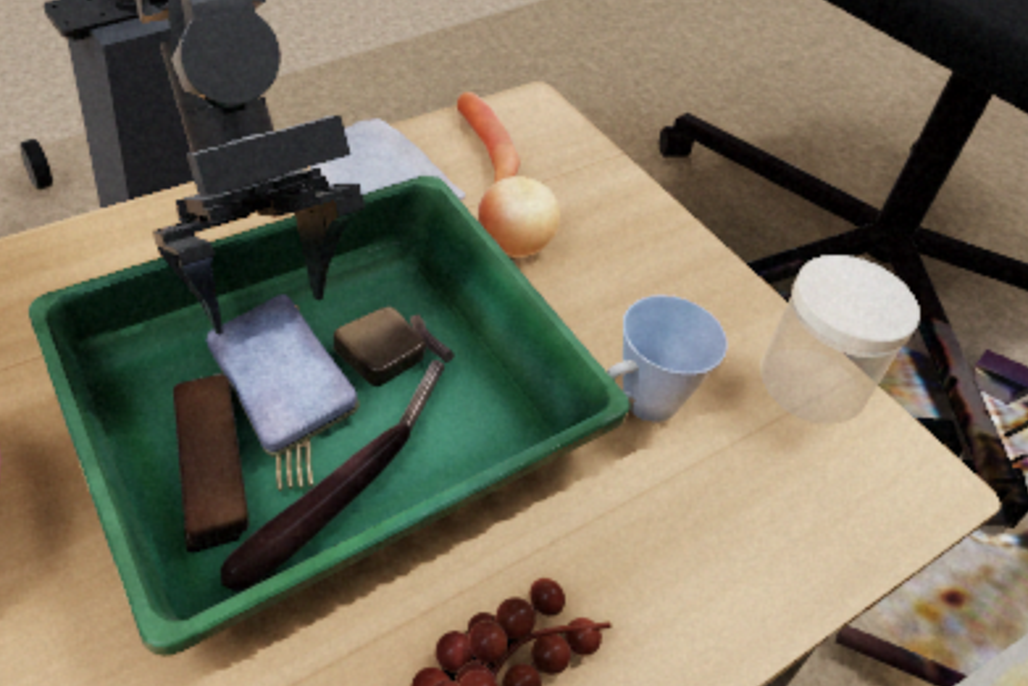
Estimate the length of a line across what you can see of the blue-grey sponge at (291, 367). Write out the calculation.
True size ≈ 6.9 cm
Endpoints: (239, 396), (324, 349)
Size in pixels = √((324 - 239)² + (396 - 349)²) = 97 px
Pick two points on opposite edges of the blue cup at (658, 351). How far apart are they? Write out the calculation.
True size ≈ 6.9 cm
Endpoints: (623, 321), (699, 387)
Size in pixels = √((699 - 623)² + (387 - 321)²) = 101 px
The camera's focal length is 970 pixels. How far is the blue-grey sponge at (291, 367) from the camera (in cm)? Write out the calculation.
Distance from the camera = focal length × true size / size in pixels = 970 × 6.9 / 97 = 69.0 cm
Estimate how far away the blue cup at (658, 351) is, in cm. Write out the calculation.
Distance from the camera = focal length × true size / size in pixels = 970 × 6.9 / 101 = 66.3 cm
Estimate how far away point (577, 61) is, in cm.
193.7
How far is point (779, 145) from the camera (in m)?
1.776
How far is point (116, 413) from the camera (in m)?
0.687
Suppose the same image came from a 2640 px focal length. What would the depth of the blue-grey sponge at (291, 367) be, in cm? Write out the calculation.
Distance from the camera = focal length × true size / size in pixels = 2640 × 6.9 / 97 = 187.8 cm
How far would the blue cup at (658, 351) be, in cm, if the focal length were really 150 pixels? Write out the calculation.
Distance from the camera = focal length × true size / size in pixels = 150 × 6.9 / 101 = 10.2 cm
